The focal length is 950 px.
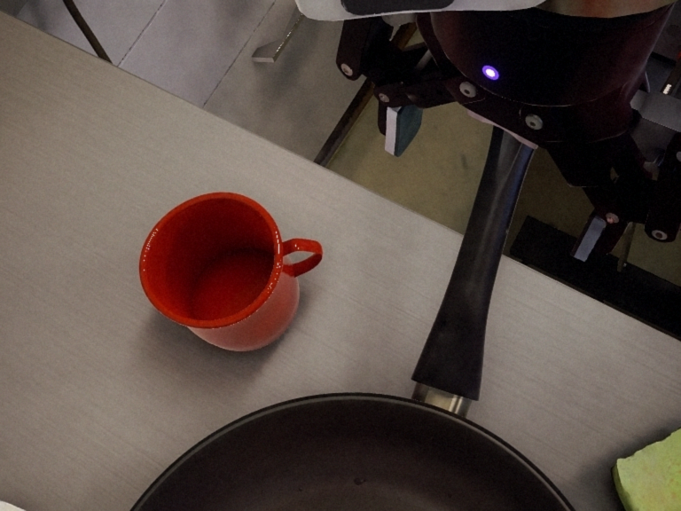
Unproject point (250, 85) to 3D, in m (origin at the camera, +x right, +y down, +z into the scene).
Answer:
(-0.124, -0.233, 1.304)

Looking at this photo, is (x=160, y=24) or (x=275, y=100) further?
(x=275, y=100)

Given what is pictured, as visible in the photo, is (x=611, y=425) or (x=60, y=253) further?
(x=60, y=253)

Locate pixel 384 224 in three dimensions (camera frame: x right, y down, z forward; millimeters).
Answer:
(31, -21, 662)

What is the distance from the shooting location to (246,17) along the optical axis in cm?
121.7

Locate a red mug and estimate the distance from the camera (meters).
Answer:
(245, 275), 0.663 meters

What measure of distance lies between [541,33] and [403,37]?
4.978 ft

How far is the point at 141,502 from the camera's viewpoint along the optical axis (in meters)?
0.561

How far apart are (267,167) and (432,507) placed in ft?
0.884

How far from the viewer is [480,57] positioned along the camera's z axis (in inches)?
11.36

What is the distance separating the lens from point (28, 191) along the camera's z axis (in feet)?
2.374

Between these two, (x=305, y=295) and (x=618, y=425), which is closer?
(x=618, y=425)

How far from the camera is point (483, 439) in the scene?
0.543m

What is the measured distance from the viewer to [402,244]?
65.5 centimetres

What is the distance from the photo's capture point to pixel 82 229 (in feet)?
2.308

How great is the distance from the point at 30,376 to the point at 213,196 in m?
0.197

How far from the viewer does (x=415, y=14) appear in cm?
34.2

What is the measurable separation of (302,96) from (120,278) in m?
0.828
